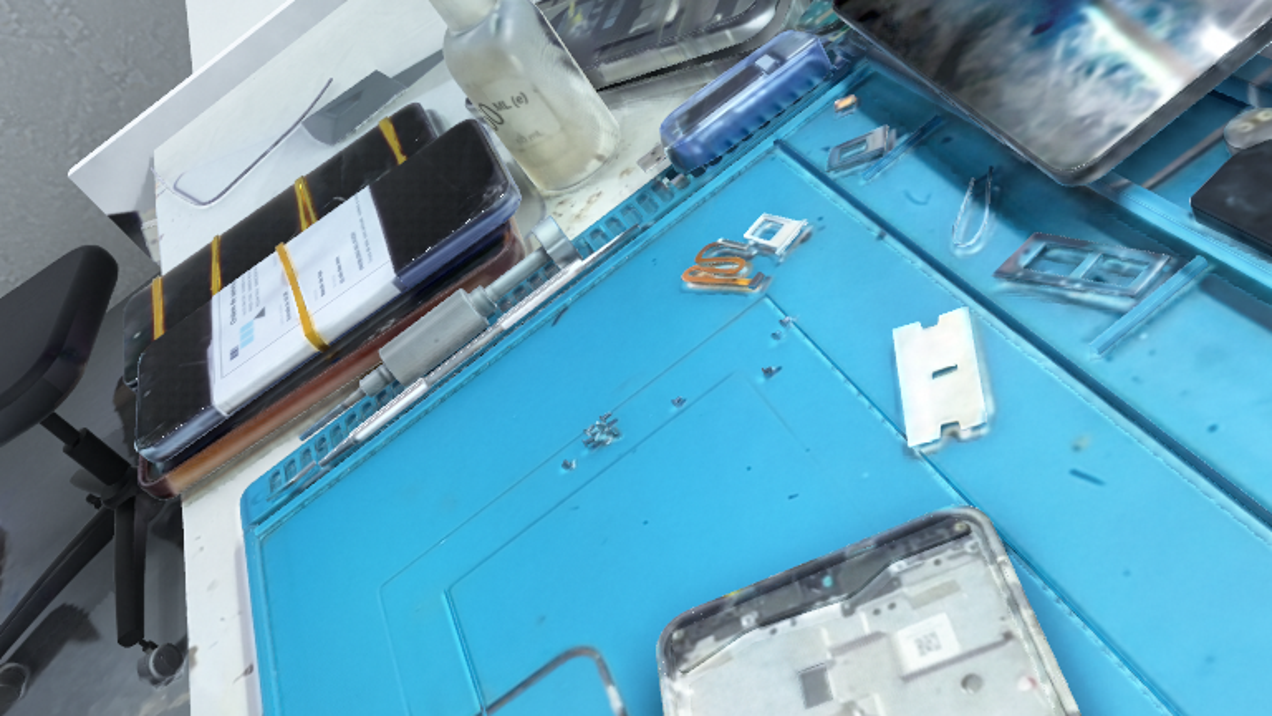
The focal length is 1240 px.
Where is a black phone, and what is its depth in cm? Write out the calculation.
Pixel: (173, 382)
Opposite edges: (135, 417), (500, 155)
Apparent span = sqrt((500 - 135)**2 + (417 - 155)**2) = 449 px
True span ~ 16.9 cm
Distance = focal length * true span / apparent span = 1240 * 16.9 / 449 = 46.7 cm
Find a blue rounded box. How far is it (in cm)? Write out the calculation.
Pixel: (706, 136)
Opposite edges: (643, 170), (819, 43)
Apparent span = sqrt((819 - 643)**2 + (170 - 43)**2) = 217 px
True span ~ 7.1 cm
Distance = focal length * true span / apparent span = 1240 * 7.1 / 217 = 40.6 cm
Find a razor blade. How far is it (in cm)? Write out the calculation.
Pixel: (938, 348)
Opposite edges: (899, 383), (978, 370)
Apparent span = sqrt((978 - 899)**2 + (383 - 370)**2) = 80 px
True span ~ 1.9 cm
Distance = focal length * true span / apparent span = 1240 * 1.9 / 80 = 29.4 cm
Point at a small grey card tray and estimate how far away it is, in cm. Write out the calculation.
Pixel: (875, 141)
Opposite edges: (826, 162), (885, 138)
Apparent span = sqrt((885 - 826)**2 + (162 - 138)**2) = 64 px
True span ~ 1.9 cm
Distance = focal length * true span / apparent span = 1240 * 1.9 / 64 = 36.8 cm
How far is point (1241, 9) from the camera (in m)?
0.293
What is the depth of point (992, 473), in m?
0.271
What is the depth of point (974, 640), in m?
0.236
